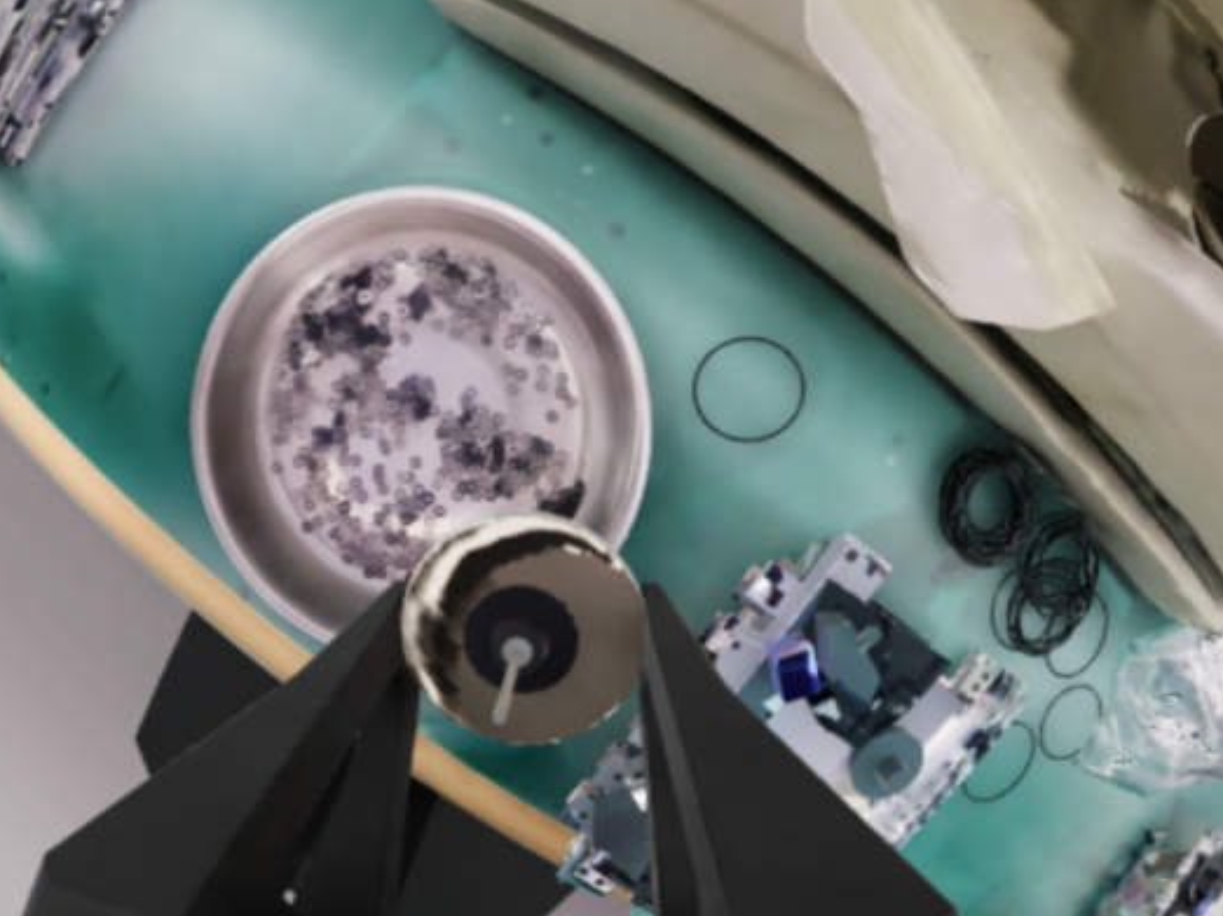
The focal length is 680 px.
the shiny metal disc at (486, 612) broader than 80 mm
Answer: No
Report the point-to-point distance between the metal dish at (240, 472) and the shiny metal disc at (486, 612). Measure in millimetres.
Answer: 128
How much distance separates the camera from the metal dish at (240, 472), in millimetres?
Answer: 188
